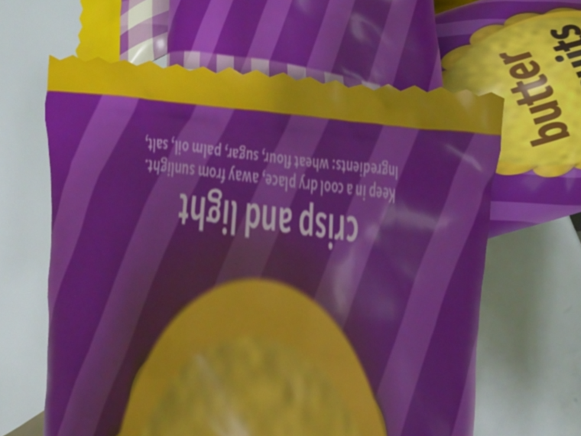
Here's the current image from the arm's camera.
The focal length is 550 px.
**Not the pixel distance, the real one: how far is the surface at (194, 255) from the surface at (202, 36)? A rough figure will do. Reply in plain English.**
In the real scene, the surface at (194, 255) and the surface at (202, 36) are separated by 8 centimetres, point to point.

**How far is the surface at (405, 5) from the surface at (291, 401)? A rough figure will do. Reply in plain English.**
As the crow flies, the surface at (405, 5) to the surface at (291, 401) is 10 centimetres.

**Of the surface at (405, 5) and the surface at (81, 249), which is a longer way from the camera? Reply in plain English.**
Between the surface at (405, 5) and the surface at (81, 249), the greater distance from the camera belongs to the surface at (405, 5).

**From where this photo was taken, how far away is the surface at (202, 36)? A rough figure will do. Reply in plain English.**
The distance from the camera to the surface at (202, 36) is 14 centimetres.

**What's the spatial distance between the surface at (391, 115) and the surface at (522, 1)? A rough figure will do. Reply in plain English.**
The distance separating the surface at (391, 115) and the surface at (522, 1) is roughly 10 centimetres.

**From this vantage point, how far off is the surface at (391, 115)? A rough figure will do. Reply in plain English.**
The scene depth at the surface at (391, 115) is 9 centimetres.

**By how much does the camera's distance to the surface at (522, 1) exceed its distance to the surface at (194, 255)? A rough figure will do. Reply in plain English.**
The offset in depth of the surface at (522, 1) relative to the surface at (194, 255) is 8 centimetres.

